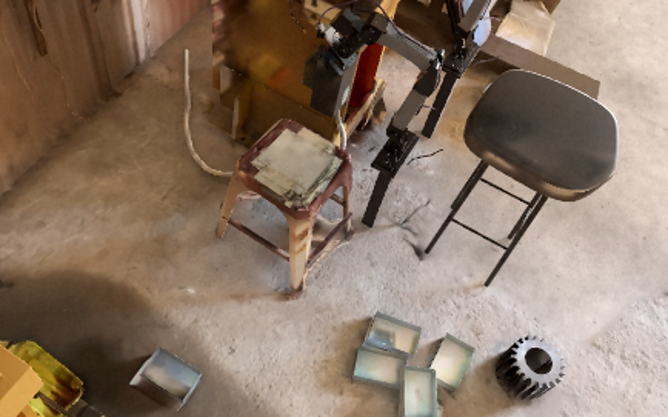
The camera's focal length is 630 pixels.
1. Calculate the distance from the metal sheet at (293, 168) to the spot at (31, 226). No need to be exact.
4 feet
2. The dark grey stool at (524, 137) vs the grey metal tray at (460, 353), which is nearer the lens?
The dark grey stool
3. Give me the range from the camera to the dark steel gear at (510, 363). No need to be exact.
8 feet
